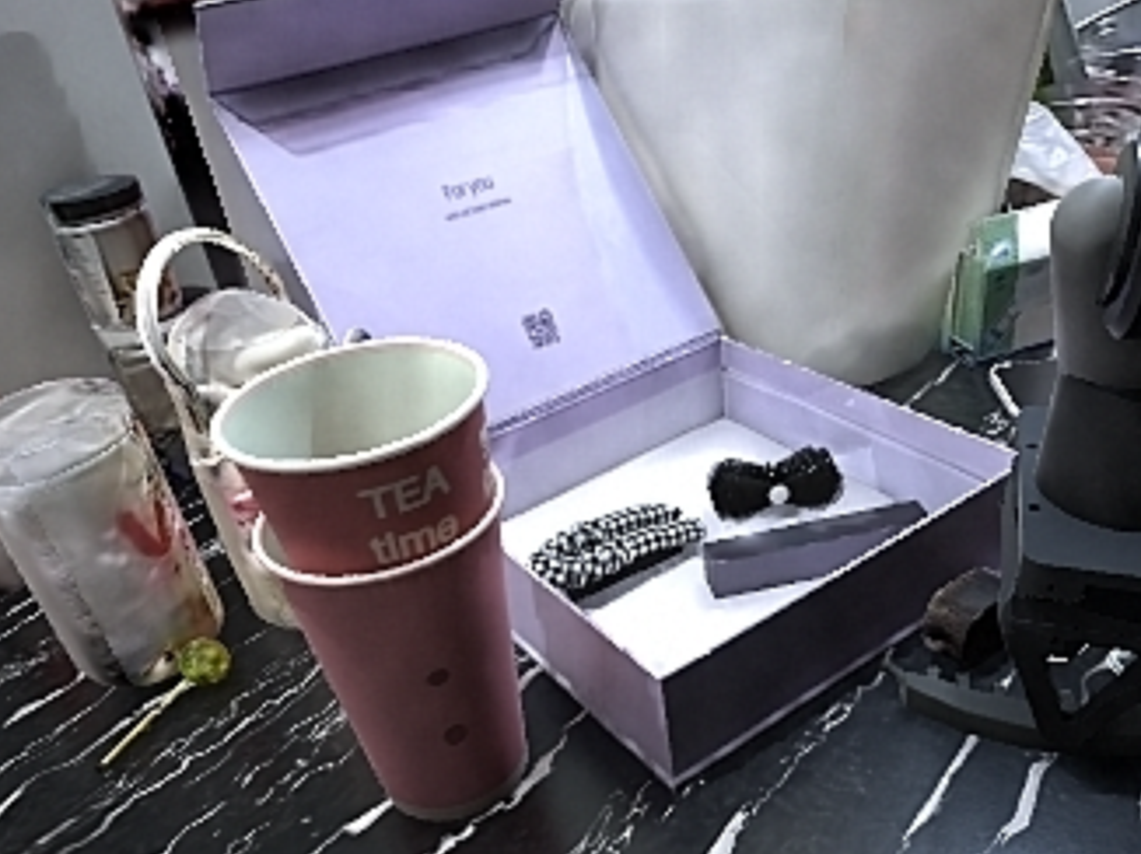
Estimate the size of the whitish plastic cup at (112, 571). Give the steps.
Actual size ≈ 15.4 cm
Opposite edges: (22, 392), (166, 678)
Apparent size = √((166 - 22)² + (678 - 392)²) = 320 px
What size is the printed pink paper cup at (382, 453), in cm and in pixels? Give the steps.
Actual size ≈ 7.7 cm
Opposite edges: (245, 481), (485, 433)
Apparent size = √((485 - 245)² + (481 - 433)²) = 245 px
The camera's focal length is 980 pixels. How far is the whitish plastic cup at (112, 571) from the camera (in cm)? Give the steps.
Distance from the camera = focal length × actual size / apparent size = 980 × 15.4 / 320 = 47.2 cm
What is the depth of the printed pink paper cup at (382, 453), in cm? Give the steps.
Distance from the camera = focal length × actual size / apparent size = 980 × 7.7 / 245 = 30.8 cm
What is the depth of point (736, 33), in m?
0.525
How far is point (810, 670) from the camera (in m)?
0.429
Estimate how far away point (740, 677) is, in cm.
40.1
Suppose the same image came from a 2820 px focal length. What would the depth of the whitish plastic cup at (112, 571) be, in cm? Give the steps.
Distance from the camera = focal length × actual size / apparent size = 2820 × 15.4 / 320 = 135.7 cm
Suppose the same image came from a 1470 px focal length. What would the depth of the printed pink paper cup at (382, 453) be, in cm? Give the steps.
Distance from the camera = focal length × actual size / apparent size = 1470 × 7.7 / 245 = 46.2 cm
